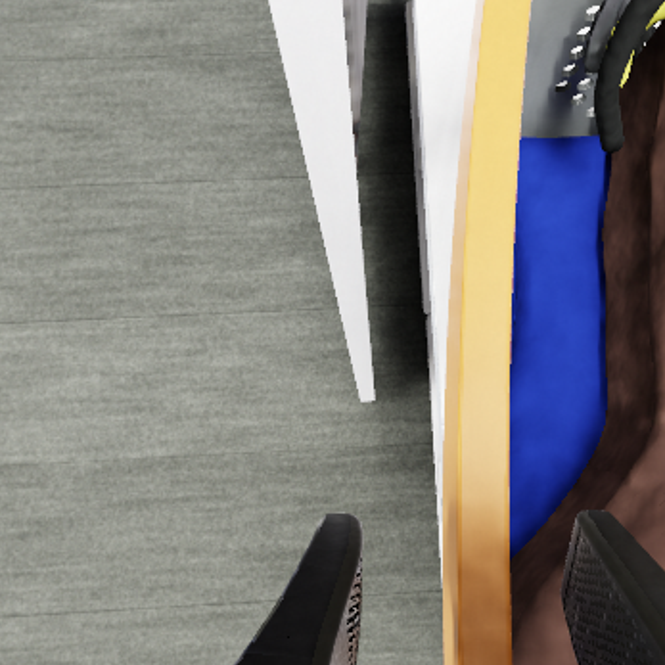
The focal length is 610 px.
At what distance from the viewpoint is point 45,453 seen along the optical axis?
1.08 metres

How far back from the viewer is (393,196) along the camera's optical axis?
1160 millimetres

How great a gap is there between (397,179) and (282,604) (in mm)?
1137

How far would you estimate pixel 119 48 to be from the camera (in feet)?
4.20

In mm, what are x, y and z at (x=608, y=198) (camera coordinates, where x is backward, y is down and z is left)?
(-280, -60, -128)

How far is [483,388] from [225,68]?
4.128ft

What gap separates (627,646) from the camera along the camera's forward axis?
0.261 ft

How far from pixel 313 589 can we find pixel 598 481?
198mm

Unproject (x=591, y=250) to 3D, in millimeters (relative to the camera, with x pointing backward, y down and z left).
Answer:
(-295, -39, -127)

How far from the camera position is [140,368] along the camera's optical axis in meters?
1.11

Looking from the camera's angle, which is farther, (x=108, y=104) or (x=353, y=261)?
(x=108, y=104)

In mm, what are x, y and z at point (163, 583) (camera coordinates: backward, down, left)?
(-1007, 423, 279)

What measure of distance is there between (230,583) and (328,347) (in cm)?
43.5

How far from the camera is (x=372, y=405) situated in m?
1.06

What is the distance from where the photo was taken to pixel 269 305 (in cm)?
112.3

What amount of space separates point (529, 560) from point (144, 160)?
113.8cm

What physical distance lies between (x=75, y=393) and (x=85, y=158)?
1.426 ft

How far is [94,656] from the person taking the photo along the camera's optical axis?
985 mm

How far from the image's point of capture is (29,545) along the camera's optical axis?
1.04m
